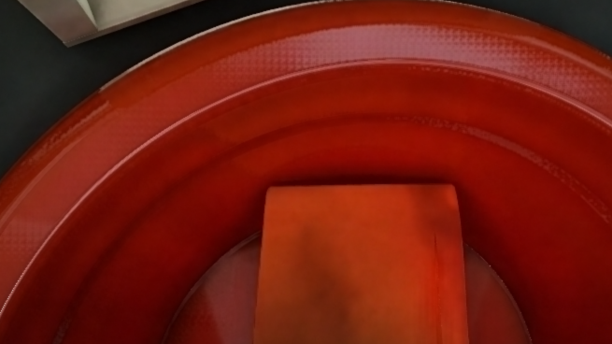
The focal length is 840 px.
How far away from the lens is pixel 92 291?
0.534 feet

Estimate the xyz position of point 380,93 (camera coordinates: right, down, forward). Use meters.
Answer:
(0.014, -0.015, 0.158)

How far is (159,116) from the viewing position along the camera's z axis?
0.144 metres

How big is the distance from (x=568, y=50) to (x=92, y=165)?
0.288 ft

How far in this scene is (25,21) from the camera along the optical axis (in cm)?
19.1

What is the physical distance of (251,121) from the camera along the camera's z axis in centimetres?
15.6

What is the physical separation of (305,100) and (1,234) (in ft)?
0.186

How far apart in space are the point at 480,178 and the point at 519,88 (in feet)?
0.112

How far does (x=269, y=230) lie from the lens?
6.83 inches

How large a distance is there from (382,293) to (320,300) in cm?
1.2

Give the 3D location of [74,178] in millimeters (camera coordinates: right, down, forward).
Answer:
(-39, 1, 143)

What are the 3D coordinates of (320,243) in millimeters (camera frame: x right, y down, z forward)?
(3, 15, 172)

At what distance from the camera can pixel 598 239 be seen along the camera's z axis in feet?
0.586

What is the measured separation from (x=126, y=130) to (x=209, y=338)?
7.0cm

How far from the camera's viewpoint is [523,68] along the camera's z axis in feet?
0.500

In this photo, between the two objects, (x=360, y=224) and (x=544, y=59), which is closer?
(x=544, y=59)

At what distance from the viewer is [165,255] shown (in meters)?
0.178

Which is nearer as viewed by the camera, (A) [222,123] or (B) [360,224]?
(A) [222,123]

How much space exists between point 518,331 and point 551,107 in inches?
2.85

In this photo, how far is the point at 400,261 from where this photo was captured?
0.557 ft
